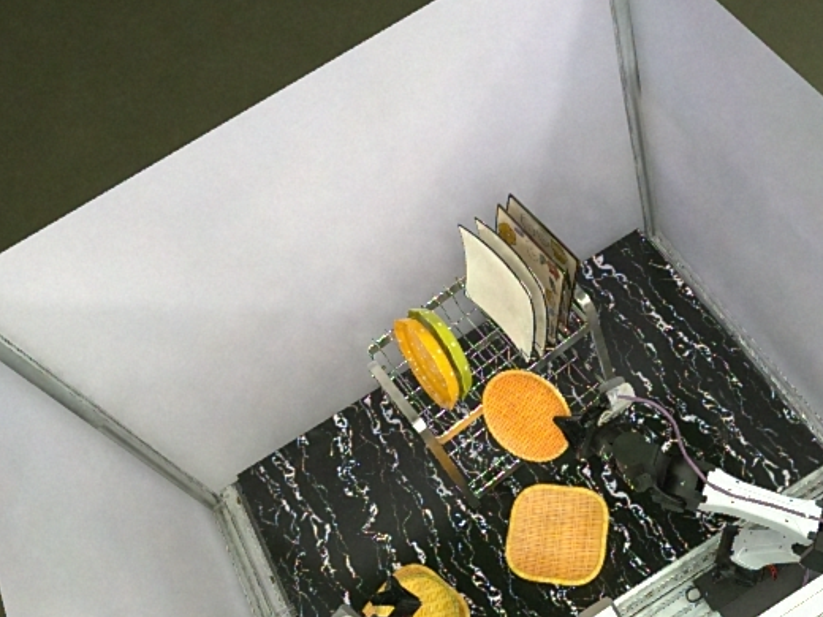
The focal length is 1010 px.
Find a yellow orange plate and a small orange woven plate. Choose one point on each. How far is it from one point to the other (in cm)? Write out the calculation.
Yellow orange plate: at (421, 356), depth ≈ 193.3 cm
Small orange woven plate: at (515, 402), depth ≈ 181.7 cm
Offset in the image plane ≈ 18.9 cm
Depth offset = 193.3 - 181.7 = 11.6 cm
Total distance = √(offset in the image plane² + depth offset²) = √(18.9² + 11.6²) = 22.2 cm
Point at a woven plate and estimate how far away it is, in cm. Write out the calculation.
Location: (556, 541)
Edges: (509, 528), (606, 540)
Size in pixels = √((606 - 509)² + (540 - 528)²) = 98 px
True size ≈ 20.0 cm
Distance = focal length × true size / size in pixels = 1010 × 20.0 / 98 = 206.1 cm
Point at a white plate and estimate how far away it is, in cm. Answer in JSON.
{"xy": [497, 288], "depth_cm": 191.9}
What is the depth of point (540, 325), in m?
1.885
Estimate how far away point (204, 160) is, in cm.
164.2
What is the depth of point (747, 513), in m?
1.584
